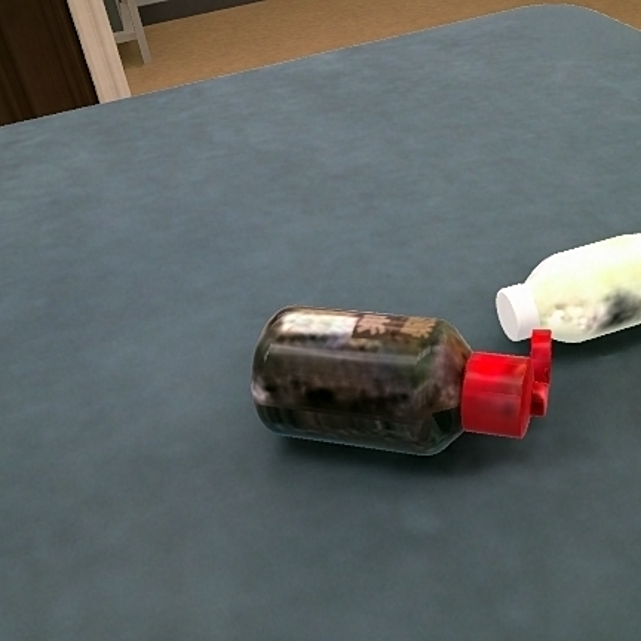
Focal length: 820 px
**Set the gripper width for the dark bottle seen at column 431, row 405: how wide is it?
[1] 183 mm [2] 94 mm [3] 358 mm [4] 48 mm**
[4]

**What's the span of the dark bottle seen at column 431, row 405 along its longest direction?
[1] 52 mm [2] 26 mm [3] 208 mm [4] 104 mm**
[4]

